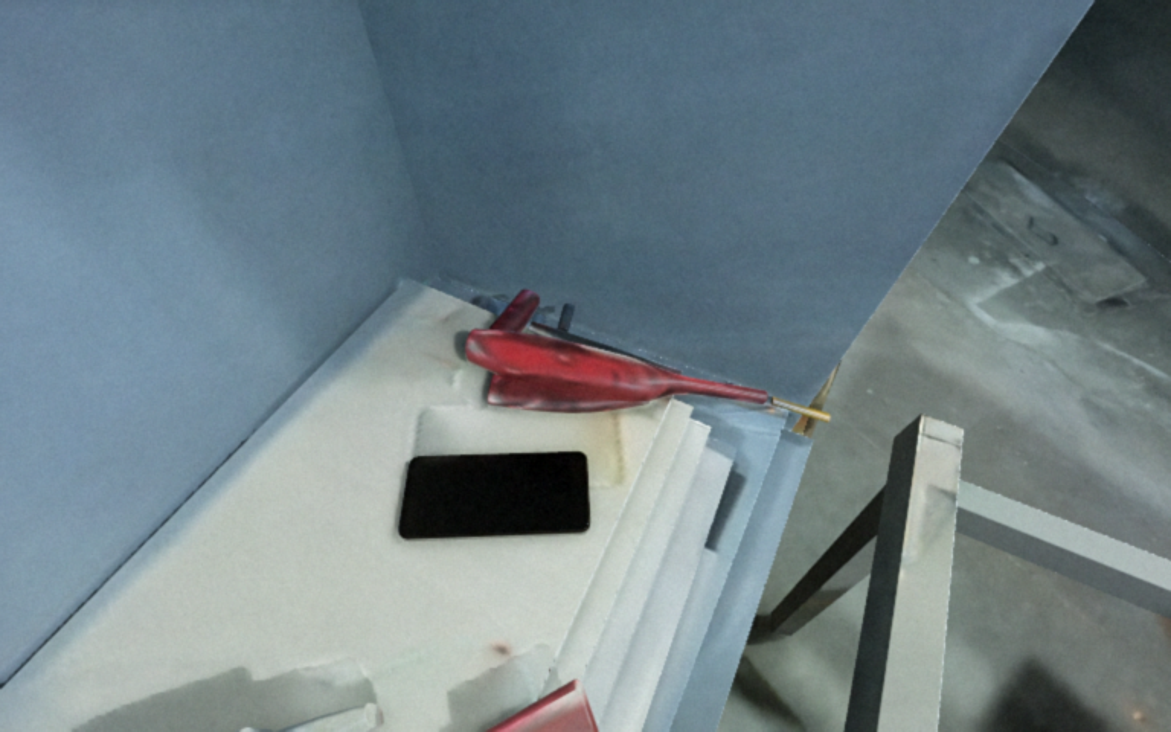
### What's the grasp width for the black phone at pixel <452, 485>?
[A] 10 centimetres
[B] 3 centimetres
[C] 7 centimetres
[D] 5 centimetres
C

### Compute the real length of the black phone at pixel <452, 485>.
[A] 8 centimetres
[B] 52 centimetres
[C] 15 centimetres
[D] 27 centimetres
C

